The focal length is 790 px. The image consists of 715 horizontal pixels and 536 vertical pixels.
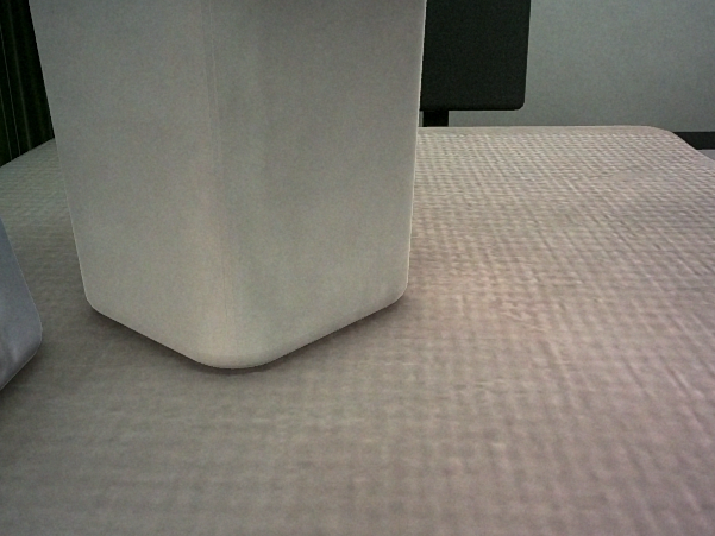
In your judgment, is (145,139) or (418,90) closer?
(145,139)

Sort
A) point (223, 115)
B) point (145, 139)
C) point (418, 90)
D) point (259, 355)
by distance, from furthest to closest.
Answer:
point (418, 90), point (259, 355), point (145, 139), point (223, 115)

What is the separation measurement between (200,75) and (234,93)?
0.01 metres

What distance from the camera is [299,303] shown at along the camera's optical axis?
333mm

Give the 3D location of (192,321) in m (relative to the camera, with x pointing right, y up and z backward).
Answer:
(-0.067, -0.022, -0.323)

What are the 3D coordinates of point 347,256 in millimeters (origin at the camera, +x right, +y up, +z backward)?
(-4, 5, -349)

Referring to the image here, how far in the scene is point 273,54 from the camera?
0.29 m

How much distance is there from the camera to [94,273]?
36.8 cm

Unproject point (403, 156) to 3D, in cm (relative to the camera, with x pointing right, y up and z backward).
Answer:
(2.1, 5.1, -36.0)

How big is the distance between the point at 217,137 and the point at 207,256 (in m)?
0.05

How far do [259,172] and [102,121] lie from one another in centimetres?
7.5

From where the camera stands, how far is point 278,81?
292 millimetres

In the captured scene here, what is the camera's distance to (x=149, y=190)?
0.31 metres

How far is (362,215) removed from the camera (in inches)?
13.74

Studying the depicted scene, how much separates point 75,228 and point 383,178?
5.71 inches

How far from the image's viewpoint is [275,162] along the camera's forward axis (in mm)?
301

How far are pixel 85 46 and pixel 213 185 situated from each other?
8.1 centimetres

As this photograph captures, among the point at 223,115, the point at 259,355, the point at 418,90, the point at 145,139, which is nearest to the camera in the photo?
the point at 223,115

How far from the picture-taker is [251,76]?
28.3 cm

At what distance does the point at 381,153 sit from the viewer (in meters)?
0.35

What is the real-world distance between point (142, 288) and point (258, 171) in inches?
3.31

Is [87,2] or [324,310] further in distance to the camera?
[324,310]

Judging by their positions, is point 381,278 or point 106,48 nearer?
point 106,48
